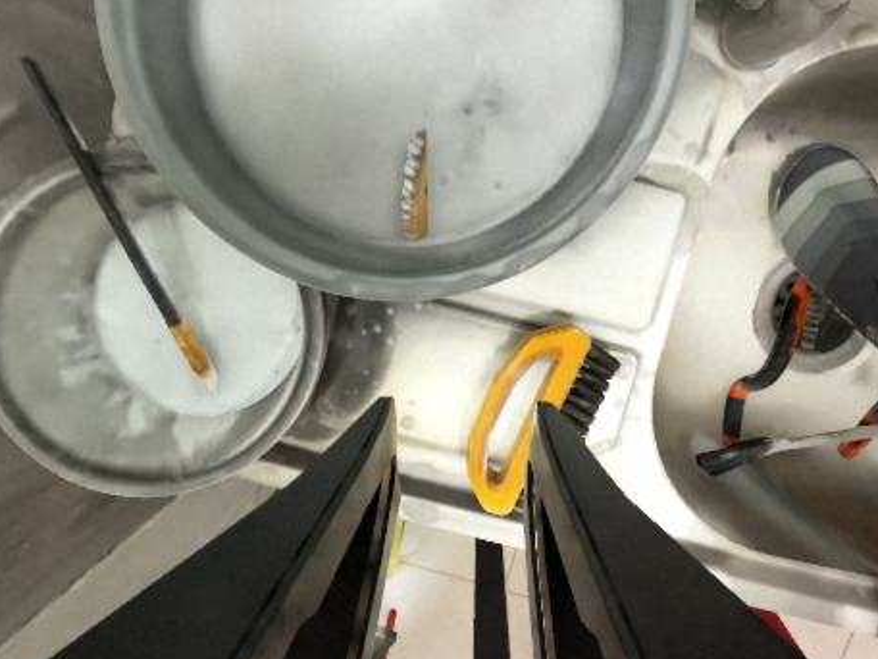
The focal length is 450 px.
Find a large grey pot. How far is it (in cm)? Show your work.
Pixel: (376, 4)
Edges: (104, 56), (686, 56)
Size in pixels = 686 - 104 = 582 px
Actual size ≈ 22.9 cm
Distance = focal length · actual size / size in pixels = 450 · 22.9 / 582 = 17.7 cm
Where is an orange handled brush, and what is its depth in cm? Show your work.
Pixel: (559, 343)
Edges: (473, 489), (592, 341)
Size in pixels = √((592 - 473)² + (489 - 341)²) = 190 px
Actual size ≈ 11.0 cm
Distance = focal length · actual size / size in pixels = 450 · 11.0 / 190 = 26.1 cm
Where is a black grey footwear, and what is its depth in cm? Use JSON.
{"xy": [830, 234], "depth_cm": 36.7}
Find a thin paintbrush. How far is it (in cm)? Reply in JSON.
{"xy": [37, 76], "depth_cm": 17.6}
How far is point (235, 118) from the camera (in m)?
0.202
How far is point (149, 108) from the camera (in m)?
0.179
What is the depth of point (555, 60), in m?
0.199
